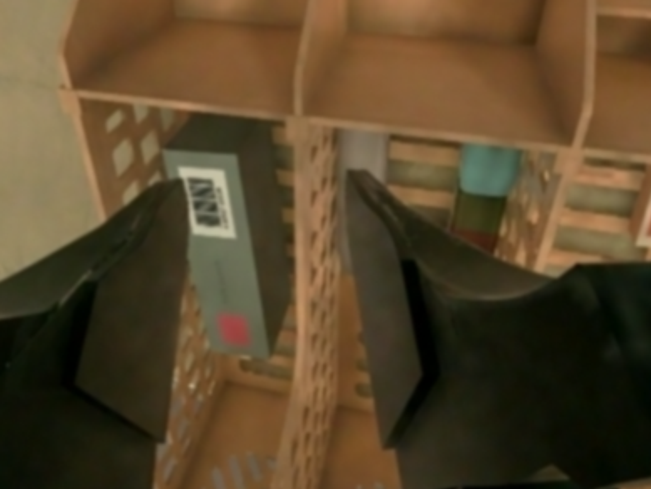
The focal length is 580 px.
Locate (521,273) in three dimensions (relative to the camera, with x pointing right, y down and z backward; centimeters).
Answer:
(2.6, 0.3, -7.9)

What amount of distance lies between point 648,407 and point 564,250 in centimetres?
27.6

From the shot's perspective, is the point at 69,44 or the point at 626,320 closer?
the point at 626,320

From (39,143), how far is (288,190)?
0.493 feet

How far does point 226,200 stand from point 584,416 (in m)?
0.22

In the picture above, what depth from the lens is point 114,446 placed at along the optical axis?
10.2cm

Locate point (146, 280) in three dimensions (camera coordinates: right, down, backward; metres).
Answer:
(-0.035, 0.006, -0.113)

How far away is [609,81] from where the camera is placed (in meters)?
0.20

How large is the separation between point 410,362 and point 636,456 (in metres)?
0.05

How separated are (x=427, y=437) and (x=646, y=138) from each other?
12.3 cm

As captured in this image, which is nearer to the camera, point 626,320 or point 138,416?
point 626,320

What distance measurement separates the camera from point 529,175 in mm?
218

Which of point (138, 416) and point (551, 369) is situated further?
point (138, 416)

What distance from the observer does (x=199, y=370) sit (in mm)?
364

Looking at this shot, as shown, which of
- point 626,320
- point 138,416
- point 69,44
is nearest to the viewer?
point 626,320

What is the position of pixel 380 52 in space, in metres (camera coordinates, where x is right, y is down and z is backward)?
(0.021, -0.076, -0.220)

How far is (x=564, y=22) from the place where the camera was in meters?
0.18

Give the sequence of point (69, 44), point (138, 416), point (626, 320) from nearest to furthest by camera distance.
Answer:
1. point (626, 320)
2. point (138, 416)
3. point (69, 44)

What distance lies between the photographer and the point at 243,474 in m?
0.37

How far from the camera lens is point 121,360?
0.323 feet

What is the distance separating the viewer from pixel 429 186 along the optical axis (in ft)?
0.94

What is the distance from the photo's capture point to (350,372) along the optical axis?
386 mm

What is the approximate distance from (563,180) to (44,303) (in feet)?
0.47
